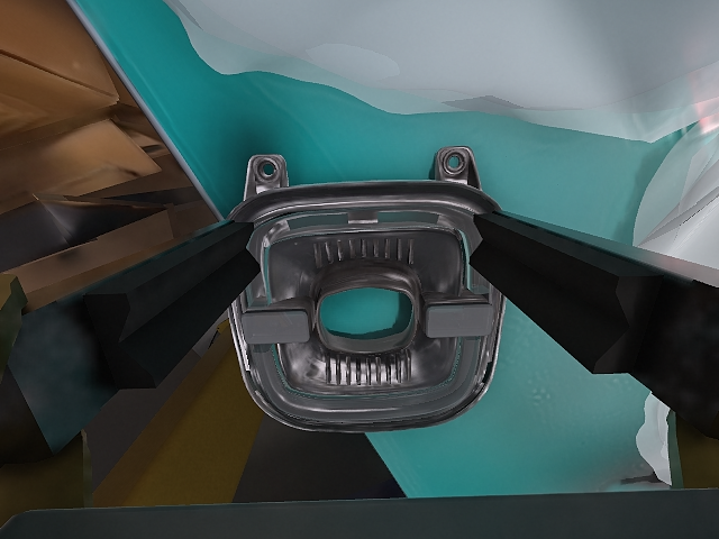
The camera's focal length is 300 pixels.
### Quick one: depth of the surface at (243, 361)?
About 14.4 cm

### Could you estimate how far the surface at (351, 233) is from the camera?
About 12.1 cm

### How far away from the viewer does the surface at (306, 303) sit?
About 13.4 cm

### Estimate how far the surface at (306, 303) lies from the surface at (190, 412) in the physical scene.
About 53.5 cm

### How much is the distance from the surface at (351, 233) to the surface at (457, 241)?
About 4.5 cm

